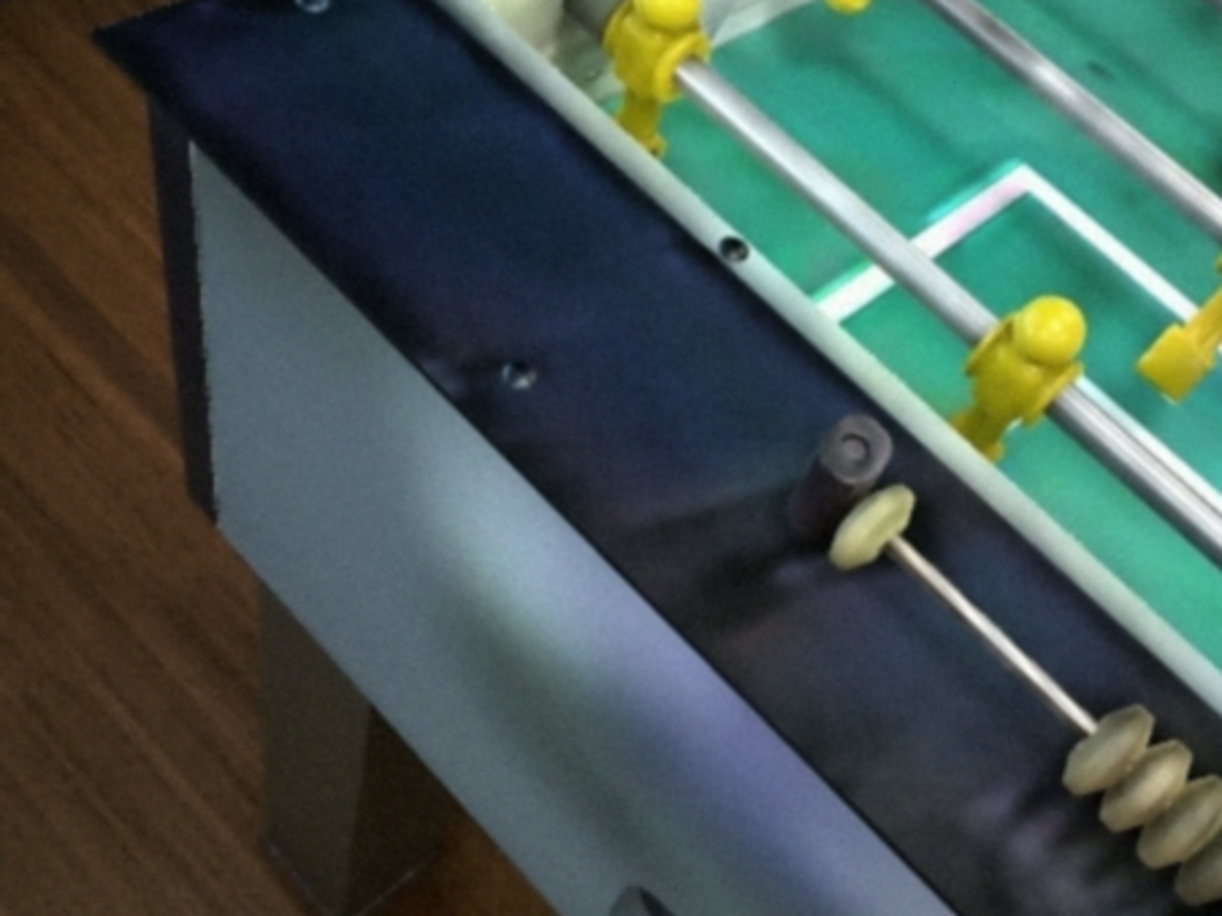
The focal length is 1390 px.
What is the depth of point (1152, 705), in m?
0.419
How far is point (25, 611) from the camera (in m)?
1.237
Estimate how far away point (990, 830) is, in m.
0.383
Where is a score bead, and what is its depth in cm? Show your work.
Pixel: (1104, 757)
Edge pixels: (1070, 789), (1147, 713)
Size in pixels = √((1147 - 1070)² + (789 - 713)²) = 108 px
Actual size ≈ 2.9 cm
Distance from the camera = focal length · actual size / size in pixels = 1390 · 2.9 / 108 = 37.3 cm
